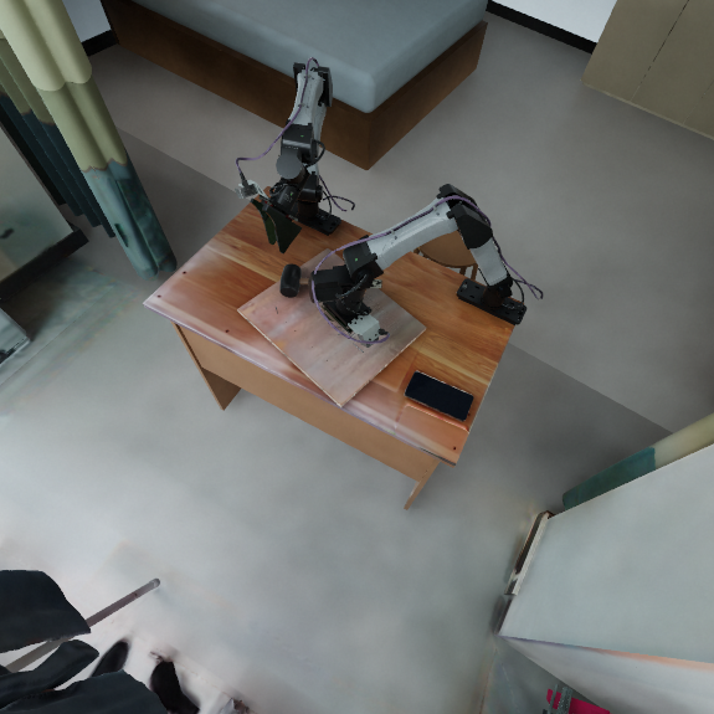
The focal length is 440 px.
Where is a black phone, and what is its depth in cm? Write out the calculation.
Location: (427, 389)
Endpoints: (408, 382), (469, 409)
Size in pixels = sqrt((469 - 408)^2 + (409 - 382)^2) = 67 px
True size: about 16.4 cm
Depth = focal length * true size / size in pixels = 440 * 16.4 / 67 = 107.7 cm
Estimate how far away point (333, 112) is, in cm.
242.5
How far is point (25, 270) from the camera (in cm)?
193.2
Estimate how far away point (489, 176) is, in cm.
270.8
